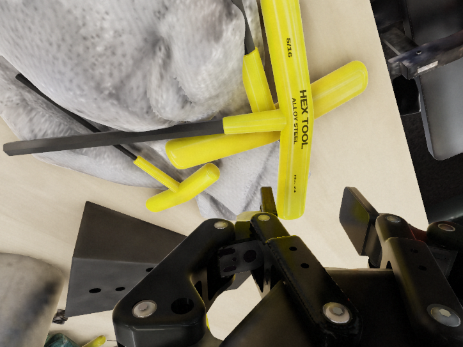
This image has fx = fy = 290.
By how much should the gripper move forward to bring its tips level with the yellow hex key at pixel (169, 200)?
Approximately 56 millimeters.

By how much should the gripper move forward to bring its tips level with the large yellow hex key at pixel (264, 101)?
Approximately 23 millimeters.

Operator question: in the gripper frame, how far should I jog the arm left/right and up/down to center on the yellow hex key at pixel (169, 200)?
You'd move 96 millimeters left and 25 millimeters down.

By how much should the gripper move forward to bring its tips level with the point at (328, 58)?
Approximately 45 millimeters.

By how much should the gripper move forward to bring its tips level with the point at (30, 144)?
Approximately 16 millimeters.

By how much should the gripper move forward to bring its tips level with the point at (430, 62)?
Approximately 142 millimeters.

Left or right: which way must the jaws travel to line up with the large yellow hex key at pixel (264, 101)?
Pretty sure it's left.

